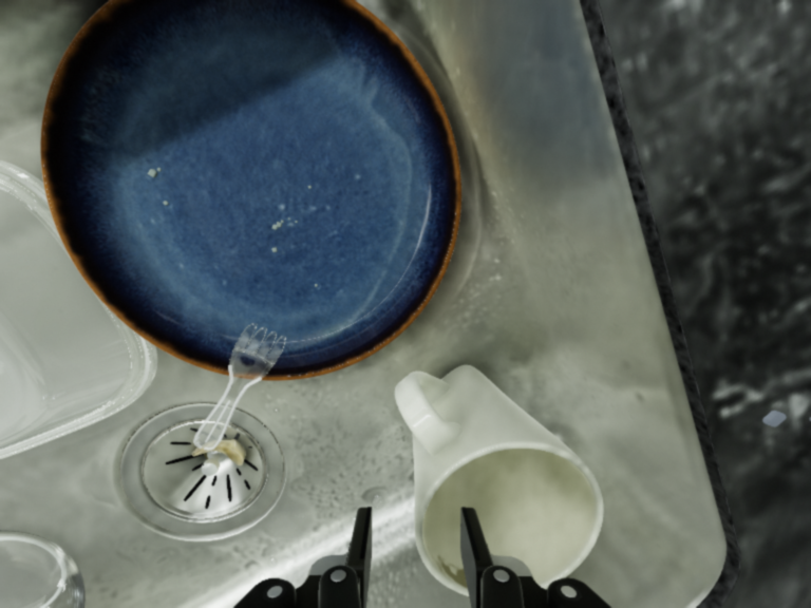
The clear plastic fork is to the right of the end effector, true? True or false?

False

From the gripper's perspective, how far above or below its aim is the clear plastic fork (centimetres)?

Nudge it 6.1 cm up.

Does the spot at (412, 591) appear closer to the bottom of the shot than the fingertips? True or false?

True.

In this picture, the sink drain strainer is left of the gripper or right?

Left for the sink drain strainer.

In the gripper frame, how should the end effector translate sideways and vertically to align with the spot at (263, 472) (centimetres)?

The alignment correction needed for the spot at (263, 472) in the gripper's frame is 11.6 cm left and 3.2 cm down.

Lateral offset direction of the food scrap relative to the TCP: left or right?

For the food scrap, it's left.

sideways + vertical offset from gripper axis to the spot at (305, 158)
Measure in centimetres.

6.4 cm left and 18.6 cm up in the gripper's own frame.

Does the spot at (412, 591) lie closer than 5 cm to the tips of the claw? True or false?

False

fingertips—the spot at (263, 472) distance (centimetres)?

Roughly 17.0 cm.

